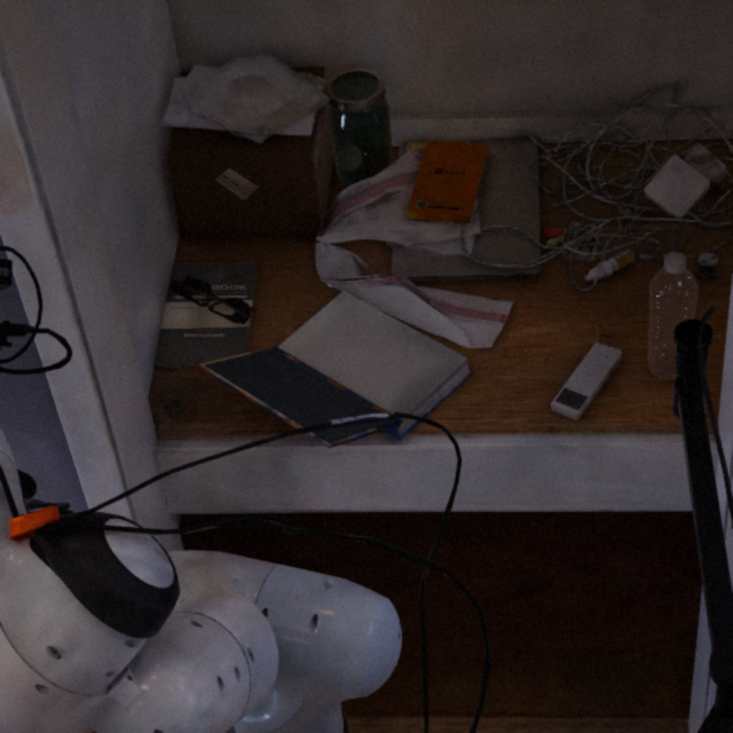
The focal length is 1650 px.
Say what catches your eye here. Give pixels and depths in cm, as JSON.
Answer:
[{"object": "crumpled paper packaging", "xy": [299, 96], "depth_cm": 243.5}, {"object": "crumpled white sheet", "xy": [462, 314], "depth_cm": 232.3}, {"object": "grey booklet", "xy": [176, 340], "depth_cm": 235.0}, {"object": "green cylindrical container", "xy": [349, 116], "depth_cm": 245.5}, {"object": "tangled white cables", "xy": [583, 146], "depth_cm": 250.2}, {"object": "book", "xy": [332, 368], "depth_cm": 225.3}]

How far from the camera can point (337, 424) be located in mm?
1358

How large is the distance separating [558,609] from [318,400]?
892mm

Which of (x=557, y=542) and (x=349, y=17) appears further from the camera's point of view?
(x=557, y=542)

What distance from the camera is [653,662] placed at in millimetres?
2779

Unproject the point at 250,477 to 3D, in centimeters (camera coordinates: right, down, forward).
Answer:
(-16.0, 15.2, 226.3)

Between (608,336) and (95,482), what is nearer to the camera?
(95,482)

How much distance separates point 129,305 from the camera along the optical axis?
7.202 feet

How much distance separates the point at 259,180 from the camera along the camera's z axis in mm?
2406

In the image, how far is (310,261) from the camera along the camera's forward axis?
2450 millimetres

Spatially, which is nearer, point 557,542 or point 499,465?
point 499,465

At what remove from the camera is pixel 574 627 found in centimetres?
284.2

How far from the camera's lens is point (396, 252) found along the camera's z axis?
2427mm

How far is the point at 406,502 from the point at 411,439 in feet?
0.400

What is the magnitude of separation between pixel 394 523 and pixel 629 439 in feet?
3.066

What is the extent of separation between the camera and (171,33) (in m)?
2.496

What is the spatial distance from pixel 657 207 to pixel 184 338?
0.726 meters

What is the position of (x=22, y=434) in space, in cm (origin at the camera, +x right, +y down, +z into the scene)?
(-43.2, 8.6, 206.9)
